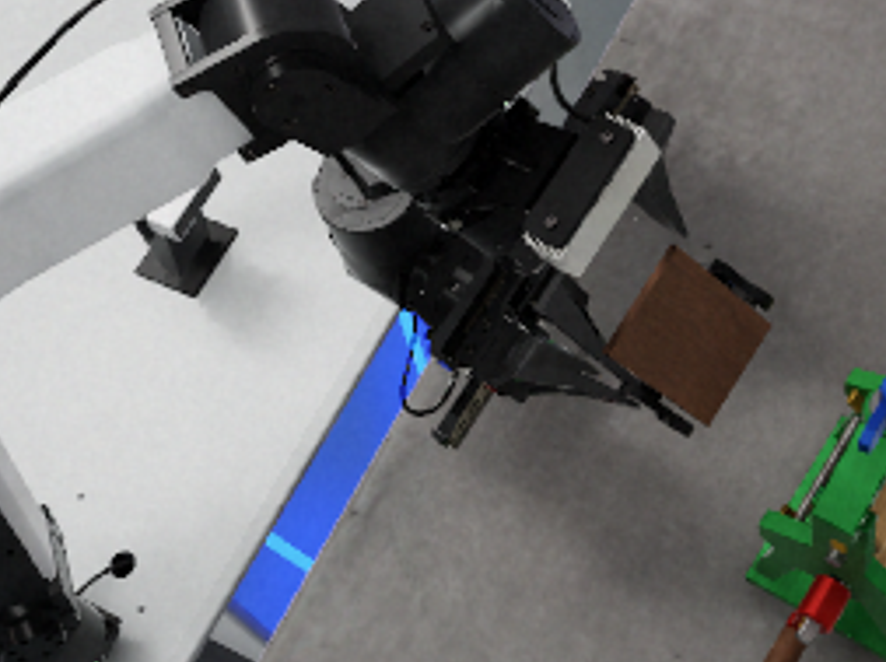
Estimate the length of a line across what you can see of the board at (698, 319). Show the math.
True size ≈ 8.8 cm
Endpoints: (644, 406), (731, 269)
Size in pixels = √((731 - 644)² + (406 - 269)²) = 162 px
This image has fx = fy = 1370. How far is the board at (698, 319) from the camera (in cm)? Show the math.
Distance = focal length · true size / size in pixels = 1370 · 8.8 / 162 = 74.4 cm
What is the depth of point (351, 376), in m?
1.004
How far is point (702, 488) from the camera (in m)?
0.909
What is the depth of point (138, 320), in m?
1.056
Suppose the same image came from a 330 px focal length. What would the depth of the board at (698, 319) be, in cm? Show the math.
Distance = focal length · true size / size in pixels = 330 · 8.8 / 162 = 17.9 cm
